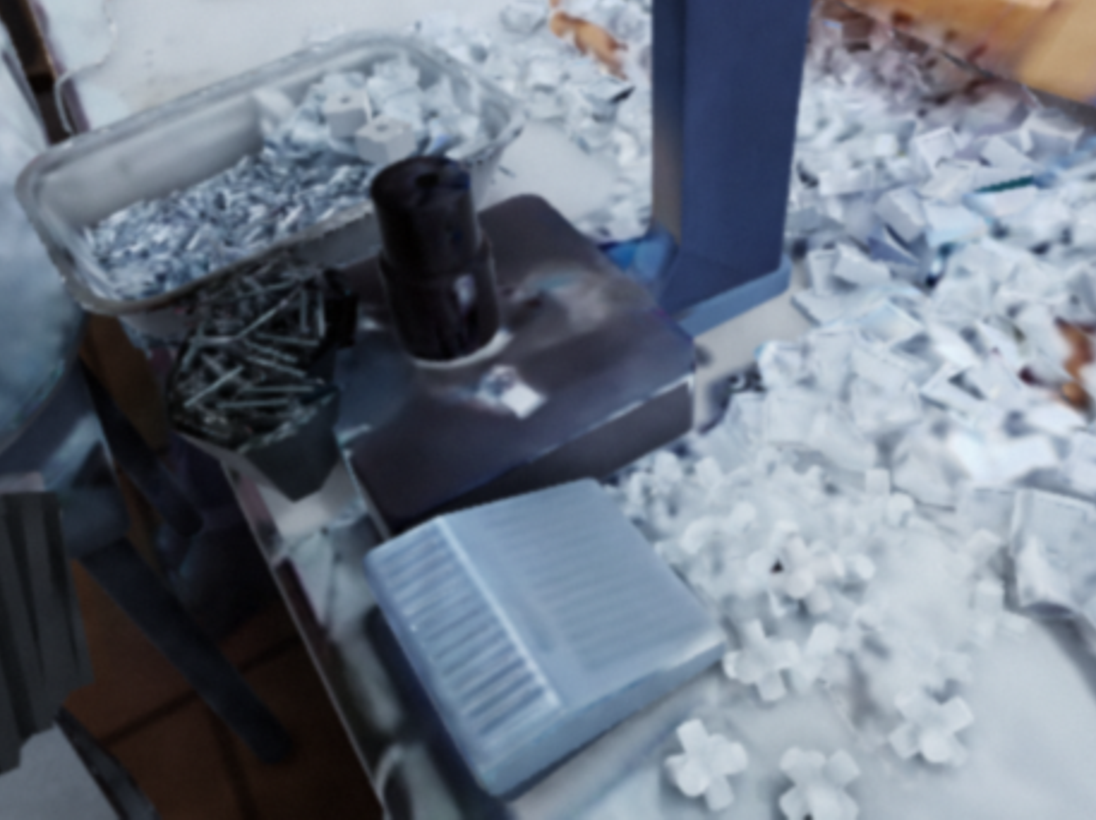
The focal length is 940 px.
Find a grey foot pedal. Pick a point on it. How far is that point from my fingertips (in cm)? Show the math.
Where the fingertips would meet: at (598, 545), depth ≈ 8.6 cm
Grey foot pedal: at (478, 619), depth ≈ 24.7 cm
Forward = object depth - fingertip depth = 24.7 - 8.6 = 16.1 cm
Right of the fingertips ≈ -2.3 cm
Down from the fingertips ≈ 5.2 cm
Straight-line distance = √(forward² + right² + down²) = √(16.1² + (-2.3)² + 5.2²) = 17.1 cm
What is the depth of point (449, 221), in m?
0.290
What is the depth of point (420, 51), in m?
0.465
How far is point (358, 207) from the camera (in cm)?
36.9
